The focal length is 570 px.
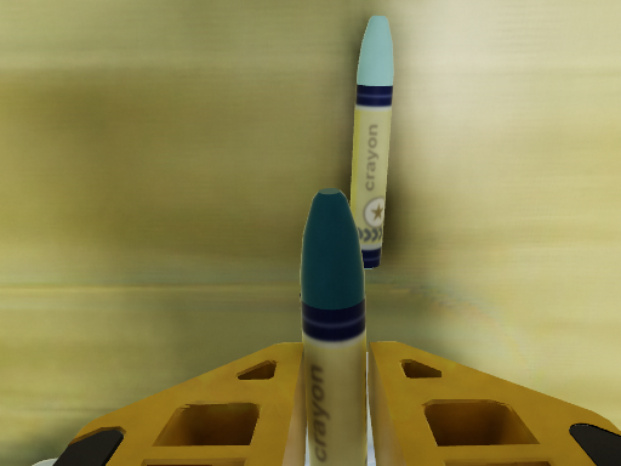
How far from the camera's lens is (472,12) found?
0.518ft

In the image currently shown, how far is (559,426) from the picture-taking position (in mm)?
66

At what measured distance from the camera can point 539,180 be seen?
0.569 ft

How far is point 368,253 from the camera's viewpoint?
17.2cm

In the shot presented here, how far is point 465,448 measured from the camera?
0.063 metres

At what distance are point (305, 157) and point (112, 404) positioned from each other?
11.6 cm

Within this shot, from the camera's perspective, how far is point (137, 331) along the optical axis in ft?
0.646

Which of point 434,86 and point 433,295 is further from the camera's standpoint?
point 433,295

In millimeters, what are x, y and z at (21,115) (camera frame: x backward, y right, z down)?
(-172, -87, -35)

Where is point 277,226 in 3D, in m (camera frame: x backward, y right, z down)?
(-0.182, -0.011, -0.002)

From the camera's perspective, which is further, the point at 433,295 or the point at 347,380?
the point at 433,295

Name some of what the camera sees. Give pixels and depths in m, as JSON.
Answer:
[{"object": "dark teal crayon", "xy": [328, 404], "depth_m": 0.092}, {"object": "light blue crayon", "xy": [377, 95], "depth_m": 0.156}]

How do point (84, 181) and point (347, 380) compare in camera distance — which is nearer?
point (347, 380)

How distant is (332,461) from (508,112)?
0.379ft

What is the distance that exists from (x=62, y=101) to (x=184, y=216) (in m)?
0.049

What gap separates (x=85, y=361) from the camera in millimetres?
202

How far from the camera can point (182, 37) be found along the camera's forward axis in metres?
0.163

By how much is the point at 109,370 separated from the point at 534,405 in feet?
0.547
